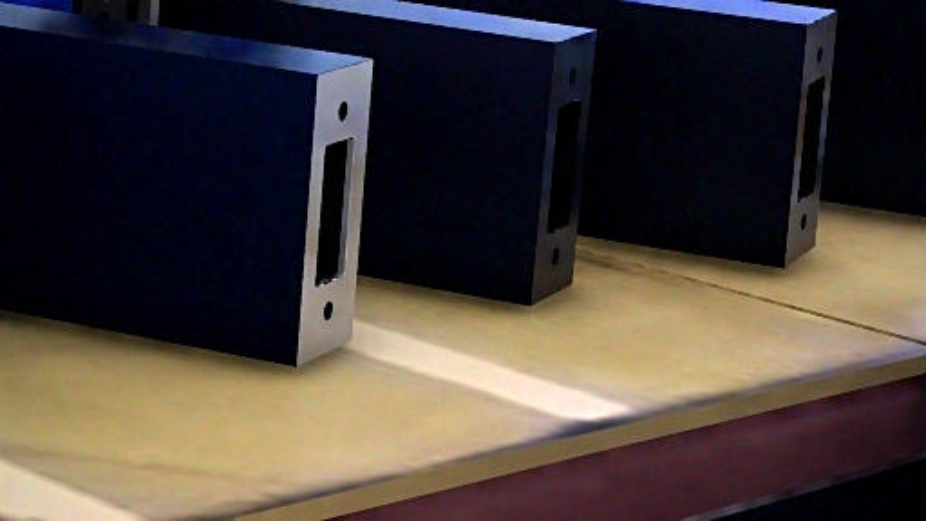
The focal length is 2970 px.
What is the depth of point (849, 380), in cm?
80.9
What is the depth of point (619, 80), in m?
0.922
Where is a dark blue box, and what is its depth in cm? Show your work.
Position in the image: (255, 179)
Opposite edges: (150, 338), (197, 32)
Apparent size = sqrt((197 - 150)**2 + (338 - 32)**2) = 310 px
Real size ~ 8.1 cm
Distance from the camera = focal length * real size / apparent size = 2970 * 8.1 / 310 = 77.6 cm
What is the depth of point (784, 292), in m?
0.892
